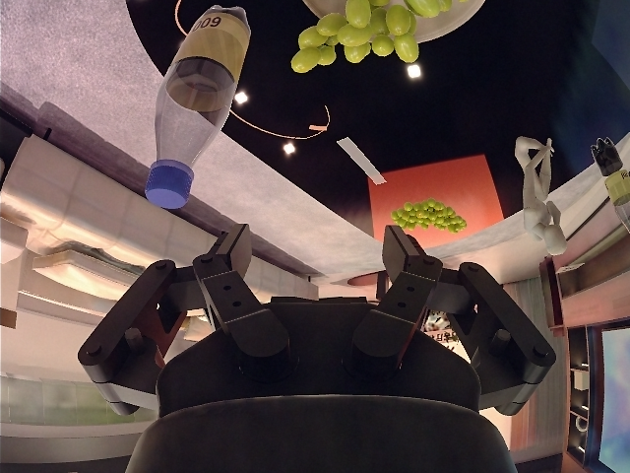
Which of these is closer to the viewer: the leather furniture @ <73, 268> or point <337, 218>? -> the leather furniture @ <73, 268>
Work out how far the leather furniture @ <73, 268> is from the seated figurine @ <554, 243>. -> 1653 millimetres
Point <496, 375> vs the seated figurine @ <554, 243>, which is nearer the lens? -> point <496, 375>
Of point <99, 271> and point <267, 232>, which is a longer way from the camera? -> point <267, 232>
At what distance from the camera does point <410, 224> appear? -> 711 millimetres
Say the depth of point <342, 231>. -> 1821 millimetres
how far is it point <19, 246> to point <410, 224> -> 1366 millimetres
